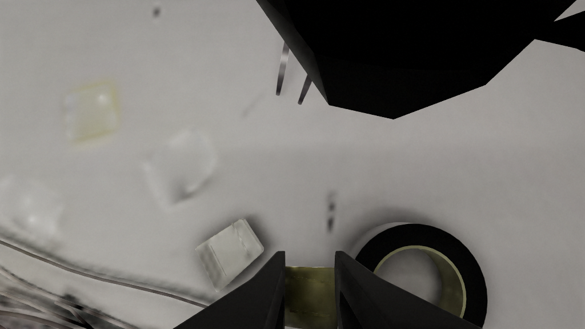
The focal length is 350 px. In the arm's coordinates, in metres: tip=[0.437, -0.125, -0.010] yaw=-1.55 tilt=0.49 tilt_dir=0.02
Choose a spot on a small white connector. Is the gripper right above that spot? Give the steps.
Small white connector: pixel (220, 269)
Spot straight below the gripper: (305, 254)
Offset right in the image: about -0.038 m
Offset up in the image: about -0.005 m
Image right, in the arm's axes = (cos(yaw), sin(yaw)) = (cos(-1.55), sin(-1.55)) = (0.021, -1.000)
Image up, in the arm's axes = (-sin(yaw), cos(yaw)) = (1.000, 0.021)
Move = offset right * image right + offset up * image up = -0.038 * (0.021, -1.000) + (-0.005) * (1.000, 0.021) = (-0.006, 0.038) m
New position = tip + move = (0.437, -0.125) + (-0.006, 0.038) = (0.431, -0.087) m
Length of the move = sqrt((-0.006)^2 + 0.038^2) = 0.038 m
Lined up (within 0.02 m)? 0.038 >= 0.02, so no
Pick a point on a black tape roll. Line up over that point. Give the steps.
Black tape roll: pixel (458, 295)
Spot straight below the gripper: (305, 254)
Offset right in the image: about 0.063 m
Offset up in the image: about -0.014 m
Image right, in the arm's axes = (cos(yaw), sin(yaw)) = (cos(-1.55), sin(-1.55)) = (0.021, -1.000)
Image up, in the arm's axes = (-sin(yaw), cos(yaw)) = (1.000, 0.021)
Move = offset right * image right + offset up * image up = 0.063 * (0.021, -1.000) + (-0.014) * (1.000, 0.021) = (-0.013, -0.063) m
New position = tip + move = (0.437, -0.125) + (-0.013, -0.063) = (0.424, -0.188) m
Length of the move = sqrt((-0.013)^2 + (-0.063)^2) = 0.064 m
Lined up already (within 0.02 m)? 0.064 >= 0.02, so no
